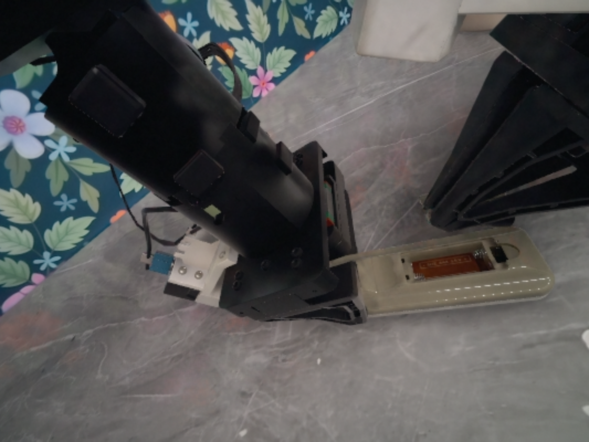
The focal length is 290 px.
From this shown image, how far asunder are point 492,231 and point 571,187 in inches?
3.01

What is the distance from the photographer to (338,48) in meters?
0.567

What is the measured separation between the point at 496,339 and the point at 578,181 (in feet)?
0.332

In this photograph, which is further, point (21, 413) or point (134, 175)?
point (21, 413)

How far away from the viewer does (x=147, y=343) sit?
0.273 meters

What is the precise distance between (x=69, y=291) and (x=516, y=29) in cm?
51.2

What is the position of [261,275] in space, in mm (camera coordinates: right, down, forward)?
(-17, 27, 143)

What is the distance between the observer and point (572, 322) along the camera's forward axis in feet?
0.577

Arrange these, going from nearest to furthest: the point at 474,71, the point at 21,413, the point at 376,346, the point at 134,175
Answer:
the point at 134,175 < the point at 376,346 < the point at 21,413 < the point at 474,71

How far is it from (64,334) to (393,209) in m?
0.399

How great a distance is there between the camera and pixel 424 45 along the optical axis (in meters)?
0.090

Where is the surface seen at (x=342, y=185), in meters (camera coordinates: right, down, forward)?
(0.029, -0.023, 0.185)

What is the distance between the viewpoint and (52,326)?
0.345m

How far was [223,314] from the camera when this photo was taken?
0.263m

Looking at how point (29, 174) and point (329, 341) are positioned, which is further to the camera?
point (29, 174)

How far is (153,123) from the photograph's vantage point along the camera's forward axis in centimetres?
9.6

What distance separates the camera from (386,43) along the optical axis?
0.298 ft

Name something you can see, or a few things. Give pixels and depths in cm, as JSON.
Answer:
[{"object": "beige remote control", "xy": [389, 280], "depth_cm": 20.4}]
